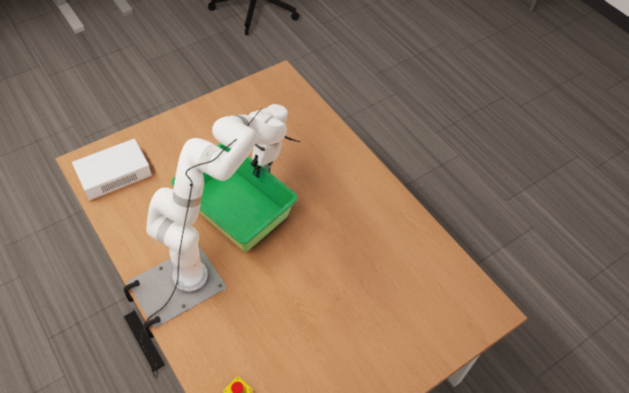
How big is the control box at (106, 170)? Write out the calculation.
Real span: about 26.1 cm
Edges: (80, 181), (144, 156)
Span in the image = sqrt((144 - 80)^2 + (181 - 156)^2) = 69 px
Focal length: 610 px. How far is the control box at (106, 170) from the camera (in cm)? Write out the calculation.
Depth = focal length * real span / span in the image = 610 * 26.1 / 69 = 230.7 cm
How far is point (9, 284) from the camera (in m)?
2.98
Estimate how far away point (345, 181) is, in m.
2.51
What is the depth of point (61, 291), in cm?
297.2
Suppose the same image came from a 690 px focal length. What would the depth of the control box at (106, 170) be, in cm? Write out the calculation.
Depth = focal length * real span / span in the image = 690 * 26.1 / 69 = 261.0 cm
